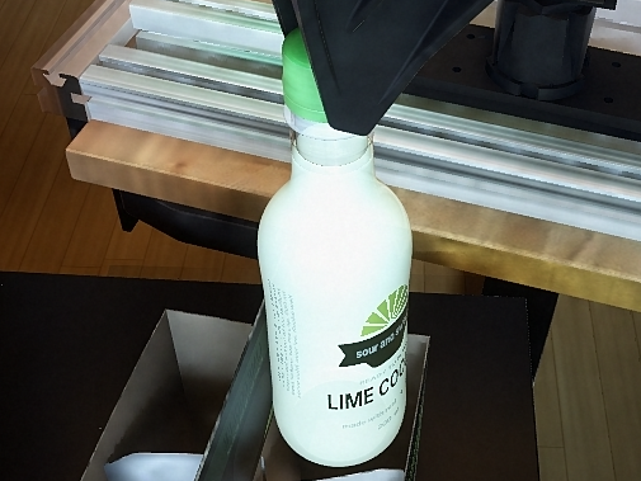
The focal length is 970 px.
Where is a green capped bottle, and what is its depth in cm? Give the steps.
Pixel: (342, 227)
Edge pixels: (262, 283), (408, 289)
Size in the image = √((408 − 262)² + (289 − 283)²) = 146 px
True size ≈ 4.5 cm
Distance = focal length × true size ÷ size in the image = 970 × 4.5 ÷ 146 = 29.9 cm
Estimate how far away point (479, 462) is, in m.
0.474
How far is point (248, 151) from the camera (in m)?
0.667
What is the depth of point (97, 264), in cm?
153.2
